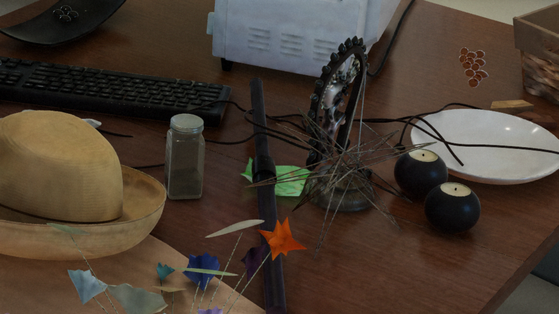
estimated 3D distance, the point at x=132, y=142 to the paper flowers at x=285, y=241 = 0.54m
3D distance between the glass jar at x=179, y=173 and the dark candle holder at x=456, y=215 = 0.36m
range to the dark candle holder at x=456, y=215 = 1.84m
the black keyboard at x=94, y=86 rearward offset from the paper flowers at x=285, y=241 = 0.59m
the glass jar at x=179, y=173 depth value = 1.87m
point-to-point distance the black keyboard at x=94, y=86–the spiky wire ornament at x=346, y=153 = 0.51m
nearer of the point at x=351, y=276 and the point at x=138, y=10 = The point at x=351, y=276
